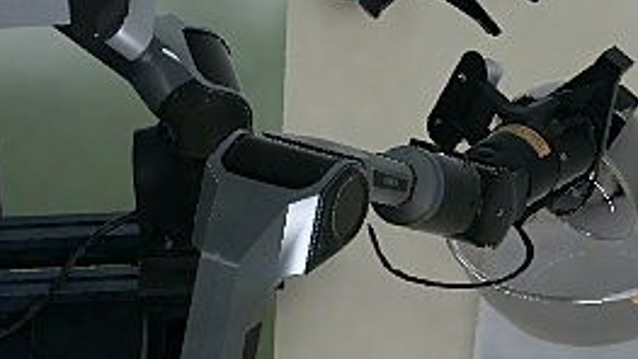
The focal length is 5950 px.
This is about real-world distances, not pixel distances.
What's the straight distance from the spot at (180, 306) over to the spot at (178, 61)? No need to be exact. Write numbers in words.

Twenty-two centimetres

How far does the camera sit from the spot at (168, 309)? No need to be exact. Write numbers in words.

Four hundred fifty-three centimetres

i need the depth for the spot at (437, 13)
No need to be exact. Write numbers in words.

Four hundred eighty-three centimetres

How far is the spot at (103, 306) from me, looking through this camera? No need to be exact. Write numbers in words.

Four hundred fifty-two centimetres

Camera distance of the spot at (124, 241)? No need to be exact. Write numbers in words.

Four hundred fifty-eight centimetres

